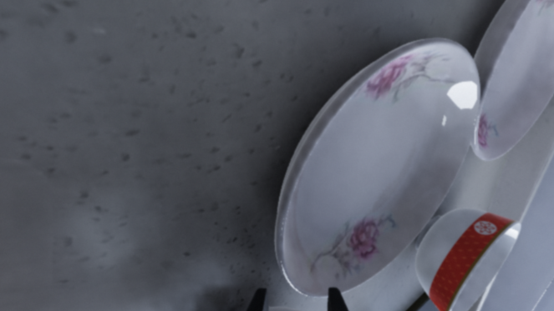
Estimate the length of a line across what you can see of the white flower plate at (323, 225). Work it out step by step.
Real span: about 14.2 cm
Edges: (292, 288), (456, 42)
Span in pixels = sqrt((456 - 292)^2 + (288 - 42)^2) = 296 px
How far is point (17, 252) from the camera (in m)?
0.096
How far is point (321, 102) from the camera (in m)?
0.147
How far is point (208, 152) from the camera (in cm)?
12.2
